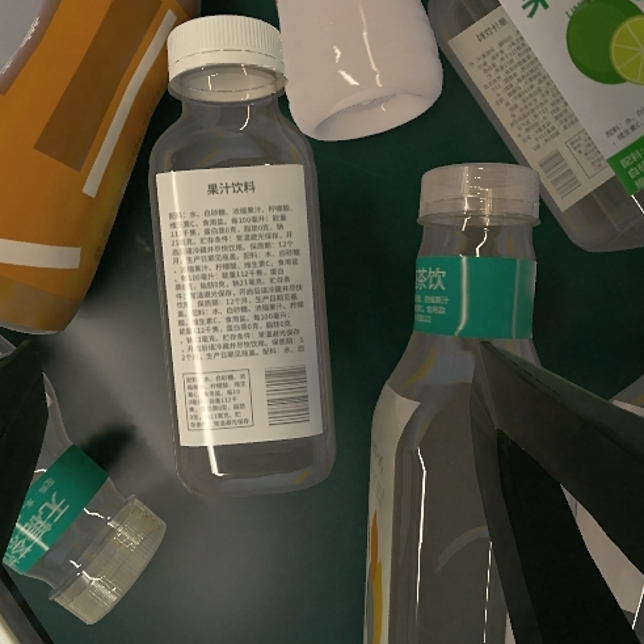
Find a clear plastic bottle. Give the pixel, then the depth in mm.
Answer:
[231, 189], 161 mm

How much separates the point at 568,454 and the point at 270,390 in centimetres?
11.6

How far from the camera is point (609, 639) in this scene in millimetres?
70

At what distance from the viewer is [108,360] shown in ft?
0.720

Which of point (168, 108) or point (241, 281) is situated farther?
point (168, 108)

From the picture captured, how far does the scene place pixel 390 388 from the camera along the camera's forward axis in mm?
194

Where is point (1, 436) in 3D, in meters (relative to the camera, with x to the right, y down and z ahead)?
(-0.049, 0.018, 0.083)

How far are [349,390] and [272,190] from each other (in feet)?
0.317

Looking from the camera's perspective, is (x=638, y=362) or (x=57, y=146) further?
(x=638, y=362)

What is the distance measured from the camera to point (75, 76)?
0.539 ft

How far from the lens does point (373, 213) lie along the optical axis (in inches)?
8.70

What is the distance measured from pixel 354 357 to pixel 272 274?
0.073 m

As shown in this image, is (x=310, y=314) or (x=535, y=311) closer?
(x=310, y=314)

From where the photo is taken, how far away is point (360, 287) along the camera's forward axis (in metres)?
0.223

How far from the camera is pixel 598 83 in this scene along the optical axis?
0.551ft

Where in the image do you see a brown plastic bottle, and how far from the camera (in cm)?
(36, 210), 16.2 cm

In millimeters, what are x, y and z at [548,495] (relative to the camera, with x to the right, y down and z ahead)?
(33, 25, 81)

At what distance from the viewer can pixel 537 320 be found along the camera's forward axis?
227 millimetres

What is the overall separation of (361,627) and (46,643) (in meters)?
0.142
